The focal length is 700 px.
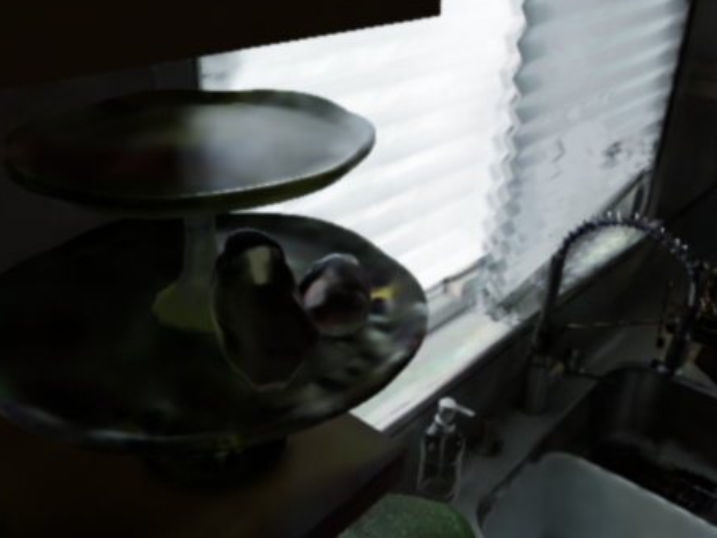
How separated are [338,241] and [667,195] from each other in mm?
1621

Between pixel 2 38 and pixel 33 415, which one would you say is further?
pixel 33 415

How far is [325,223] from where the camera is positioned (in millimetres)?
600

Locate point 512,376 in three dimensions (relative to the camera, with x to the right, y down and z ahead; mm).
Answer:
(319, 223, 1490)

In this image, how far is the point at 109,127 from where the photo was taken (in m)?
0.457

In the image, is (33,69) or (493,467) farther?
(493,467)

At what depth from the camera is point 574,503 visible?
1.379 metres

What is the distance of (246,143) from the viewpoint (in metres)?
0.432

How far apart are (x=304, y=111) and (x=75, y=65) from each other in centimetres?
27.1

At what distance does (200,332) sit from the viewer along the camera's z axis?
1.498ft

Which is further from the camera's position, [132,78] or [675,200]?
[675,200]

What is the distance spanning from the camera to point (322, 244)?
58.1cm

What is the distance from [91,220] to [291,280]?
31.0 cm

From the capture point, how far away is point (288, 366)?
15.25 inches

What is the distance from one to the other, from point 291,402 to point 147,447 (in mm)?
85

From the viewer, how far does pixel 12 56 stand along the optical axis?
0.225 metres

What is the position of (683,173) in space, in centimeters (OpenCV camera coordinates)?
(89.2, -26.6, 199.8)
